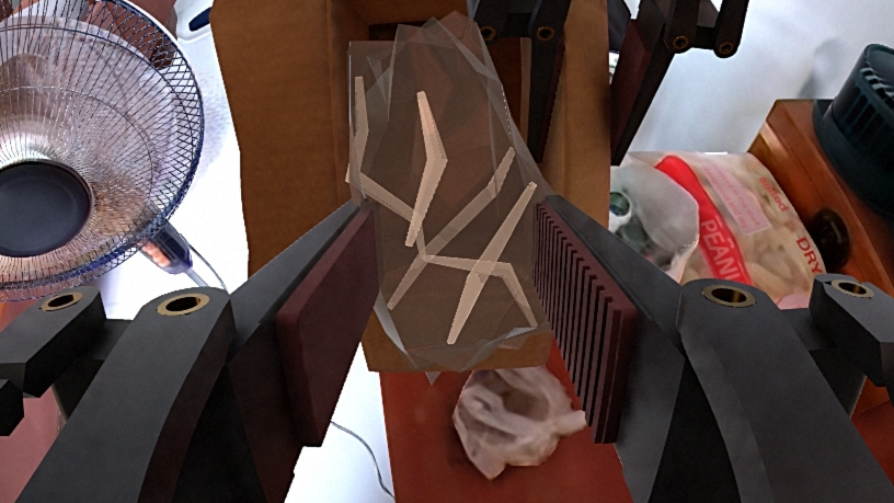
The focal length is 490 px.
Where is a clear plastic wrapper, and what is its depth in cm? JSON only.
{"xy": [479, 167], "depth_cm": 10.7}
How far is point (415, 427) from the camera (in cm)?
32.4
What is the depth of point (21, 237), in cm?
37.0
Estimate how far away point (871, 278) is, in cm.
27.8
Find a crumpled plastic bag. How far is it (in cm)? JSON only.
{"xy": [529, 425], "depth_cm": 27.2}
